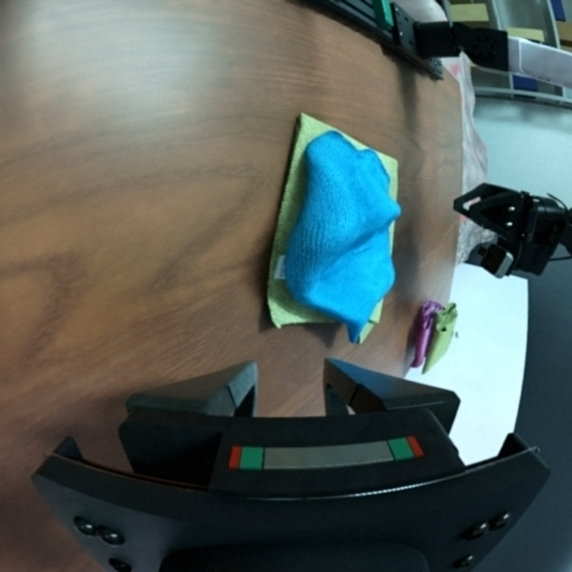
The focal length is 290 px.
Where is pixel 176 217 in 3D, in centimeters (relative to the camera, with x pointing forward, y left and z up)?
(15.8, 6.4, 4.1)

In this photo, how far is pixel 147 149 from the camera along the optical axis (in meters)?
0.133

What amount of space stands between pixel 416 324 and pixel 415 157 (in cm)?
40.3

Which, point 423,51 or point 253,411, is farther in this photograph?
point 423,51

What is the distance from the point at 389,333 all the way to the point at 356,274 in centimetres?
27.2

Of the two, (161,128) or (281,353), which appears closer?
(161,128)

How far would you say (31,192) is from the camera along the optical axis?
9.3 cm

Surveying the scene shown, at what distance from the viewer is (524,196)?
11.08 inches

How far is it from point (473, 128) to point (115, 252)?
179.0cm

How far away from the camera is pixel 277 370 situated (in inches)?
10.61

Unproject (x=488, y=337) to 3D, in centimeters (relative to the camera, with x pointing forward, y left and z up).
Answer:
(79.2, -67.8, -17.1)

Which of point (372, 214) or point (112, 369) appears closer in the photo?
point (112, 369)

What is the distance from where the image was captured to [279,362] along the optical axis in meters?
0.269

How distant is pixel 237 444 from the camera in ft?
0.151

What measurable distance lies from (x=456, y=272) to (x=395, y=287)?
96.1 cm

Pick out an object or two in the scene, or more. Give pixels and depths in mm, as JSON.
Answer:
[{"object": "purple cloth", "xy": [428, 318], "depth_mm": 605}, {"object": "blue cloth", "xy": [351, 246], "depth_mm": 255}, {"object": "folded green cloth", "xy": [439, 337], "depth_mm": 566}]

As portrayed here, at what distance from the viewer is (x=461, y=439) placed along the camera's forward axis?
0.514 m

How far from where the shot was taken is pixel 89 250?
0.124m
